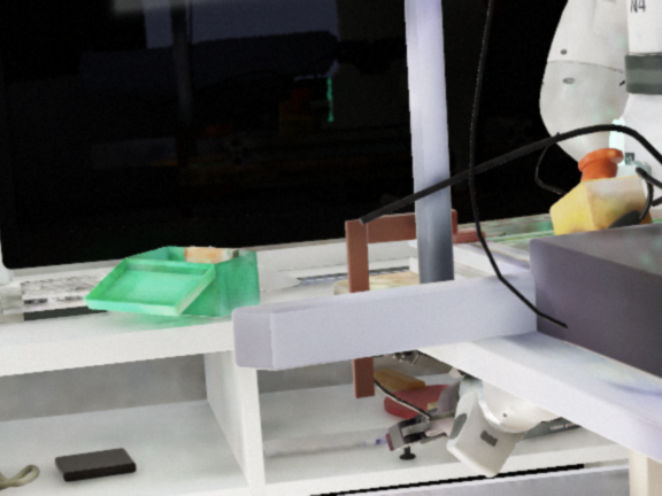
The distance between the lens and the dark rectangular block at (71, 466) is 2.28 m.
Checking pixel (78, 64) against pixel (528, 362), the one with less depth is pixel (528, 362).
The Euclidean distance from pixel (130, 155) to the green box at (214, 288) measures 0.28 m.
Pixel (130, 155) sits 2.36 m from the camera.
